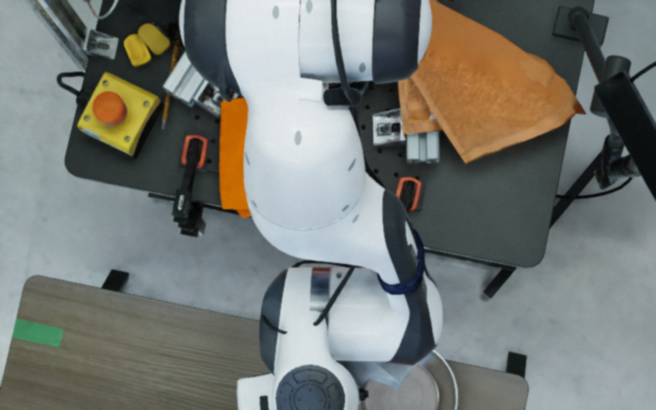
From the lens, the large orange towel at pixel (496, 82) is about seven feet away.
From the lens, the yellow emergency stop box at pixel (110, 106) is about seven feet away.
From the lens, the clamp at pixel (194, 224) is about seven feet away.
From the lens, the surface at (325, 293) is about six feet away.
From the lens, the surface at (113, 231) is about nine feet away.
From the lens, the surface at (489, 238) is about seven feet away.
